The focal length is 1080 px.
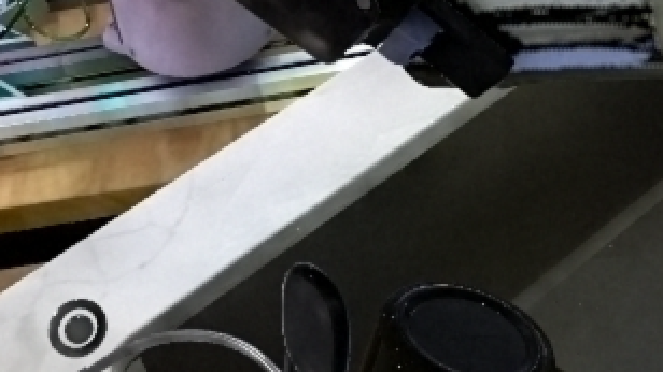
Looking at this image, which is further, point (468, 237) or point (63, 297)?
point (468, 237)

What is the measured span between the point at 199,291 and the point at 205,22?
0.39 metres

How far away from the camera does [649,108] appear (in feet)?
2.76

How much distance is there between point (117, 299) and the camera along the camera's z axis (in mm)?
608

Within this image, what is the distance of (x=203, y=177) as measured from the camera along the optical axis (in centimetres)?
66.8

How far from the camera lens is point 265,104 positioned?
97.9 centimetres

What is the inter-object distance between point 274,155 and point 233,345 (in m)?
0.27

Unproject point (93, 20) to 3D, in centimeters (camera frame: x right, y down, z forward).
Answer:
(-24.9, -17.4, 112.4)

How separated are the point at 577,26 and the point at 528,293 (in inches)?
21.71

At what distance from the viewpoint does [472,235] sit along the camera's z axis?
76.7cm

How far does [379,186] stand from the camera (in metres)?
0.67

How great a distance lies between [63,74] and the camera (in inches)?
40.54

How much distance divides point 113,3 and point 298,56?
0.569ft

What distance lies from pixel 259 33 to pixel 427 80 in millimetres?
613

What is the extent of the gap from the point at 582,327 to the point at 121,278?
1.263 ft

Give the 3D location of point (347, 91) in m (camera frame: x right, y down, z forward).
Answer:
(0.010, -0.062, 0.706)

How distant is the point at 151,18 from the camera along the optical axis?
941 millimetres

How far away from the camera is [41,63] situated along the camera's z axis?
102.6 cm

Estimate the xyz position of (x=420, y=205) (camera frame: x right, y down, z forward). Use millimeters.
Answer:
(58, 13, 709)
